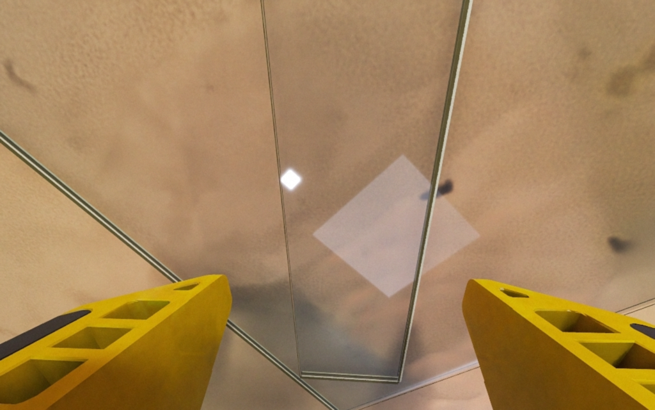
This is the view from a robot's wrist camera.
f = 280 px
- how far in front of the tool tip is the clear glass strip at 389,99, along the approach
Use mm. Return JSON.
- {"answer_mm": 19}
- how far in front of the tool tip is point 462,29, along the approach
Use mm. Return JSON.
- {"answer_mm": 18}
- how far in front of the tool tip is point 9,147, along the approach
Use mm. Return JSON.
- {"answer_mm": 20}
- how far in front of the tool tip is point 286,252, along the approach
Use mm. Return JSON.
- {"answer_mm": 17}
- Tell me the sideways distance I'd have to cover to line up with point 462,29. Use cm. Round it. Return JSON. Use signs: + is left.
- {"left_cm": -3}
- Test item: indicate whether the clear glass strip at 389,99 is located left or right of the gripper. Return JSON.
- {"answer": "right"}
